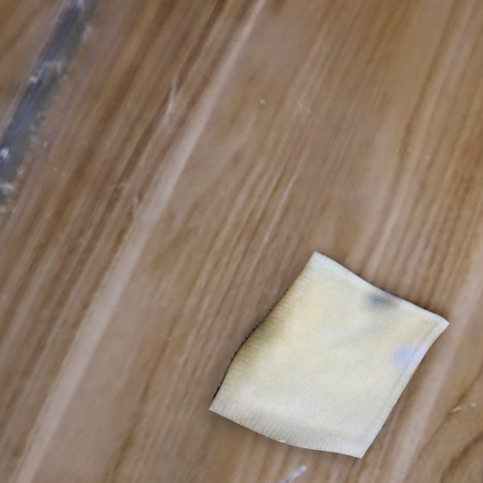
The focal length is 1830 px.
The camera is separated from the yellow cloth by nine hundred forty-two millimetres.
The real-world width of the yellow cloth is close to eighty-four millimetres.
